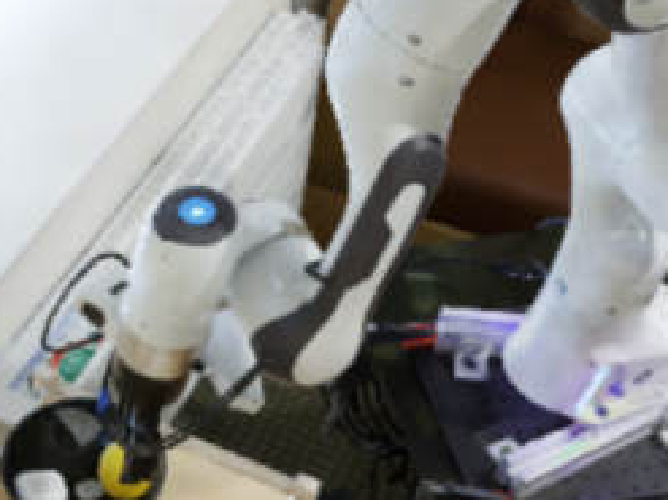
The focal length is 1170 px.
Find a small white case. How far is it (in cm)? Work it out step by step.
Pixel: (44, 490)
Edges: (16, 489), (67, 489)
Size in the image = 67 − 16 = 51 px
Physical size ≈ 5.9 cm
Distance from the camera = focal length × physical size / size in the image = 1170 × 5.9 / 51 = 135.4 cm
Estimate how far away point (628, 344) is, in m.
1.27
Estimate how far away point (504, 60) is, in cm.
237.3
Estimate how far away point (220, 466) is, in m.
1.41
